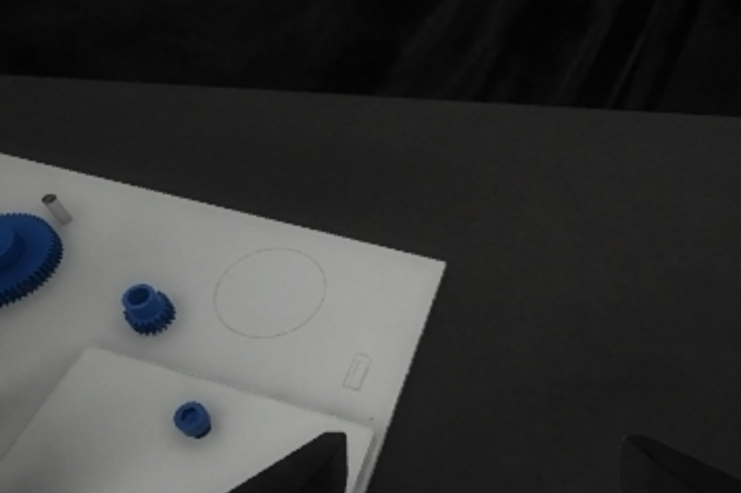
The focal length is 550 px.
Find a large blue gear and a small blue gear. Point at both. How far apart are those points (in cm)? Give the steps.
Large blue gear: pixel (26, 260), depth ~ 30.3 cm
Small blue gear: pixel (147, 308), depth ~ 27.7 cm
Offset in the image plane ~ 8.5 cm
Depth offset = 30.3 - 27.7 = 2.6 cm
Distance = sqrt(offset in the image plane**2 + depth offset**2) = sqrt(8.5**2 + 2.6**2) = 8.9 cm
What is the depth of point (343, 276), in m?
0.314
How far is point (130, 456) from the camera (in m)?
0.238
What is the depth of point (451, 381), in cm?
28.6
